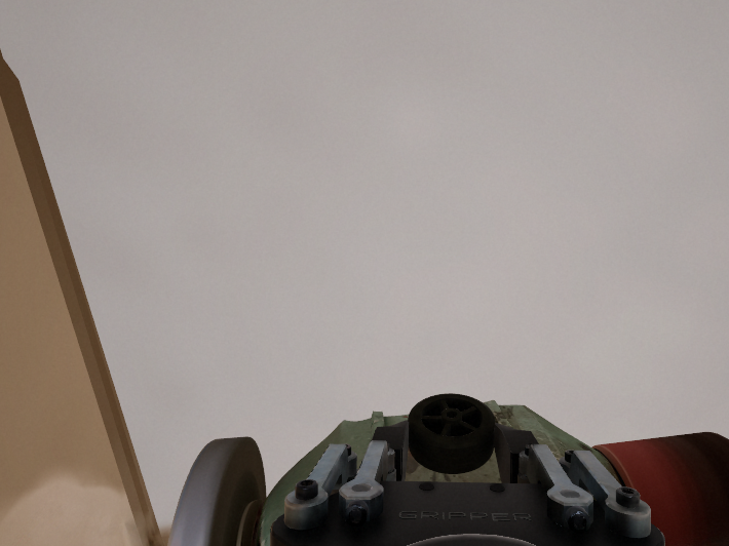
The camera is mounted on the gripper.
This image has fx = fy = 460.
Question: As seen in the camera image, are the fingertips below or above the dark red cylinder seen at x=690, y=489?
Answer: Above

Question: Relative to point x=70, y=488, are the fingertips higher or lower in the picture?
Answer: Higher

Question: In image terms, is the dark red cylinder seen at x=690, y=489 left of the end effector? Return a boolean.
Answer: False

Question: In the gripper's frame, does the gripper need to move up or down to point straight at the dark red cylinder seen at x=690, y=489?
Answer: Down

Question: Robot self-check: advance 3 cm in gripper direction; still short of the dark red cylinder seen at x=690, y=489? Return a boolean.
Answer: True

